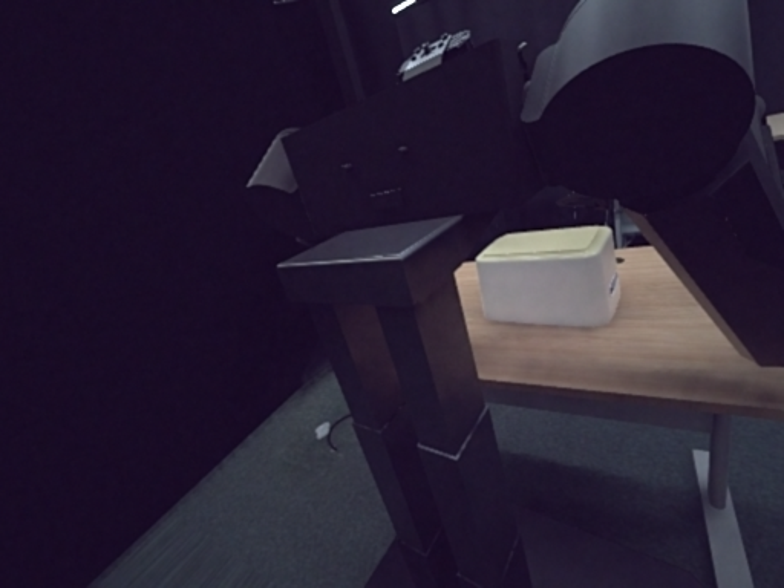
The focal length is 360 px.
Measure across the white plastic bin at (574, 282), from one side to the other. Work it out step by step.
Physical size ≈ 20.6 cm
Edge pixels: (544, 231), (552, 324)
Size in the image = sqrt((552 - 544)^2 + (324 - 231)^2) = 93 px
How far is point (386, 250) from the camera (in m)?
0.273
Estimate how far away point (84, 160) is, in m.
1.235
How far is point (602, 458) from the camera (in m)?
1.150
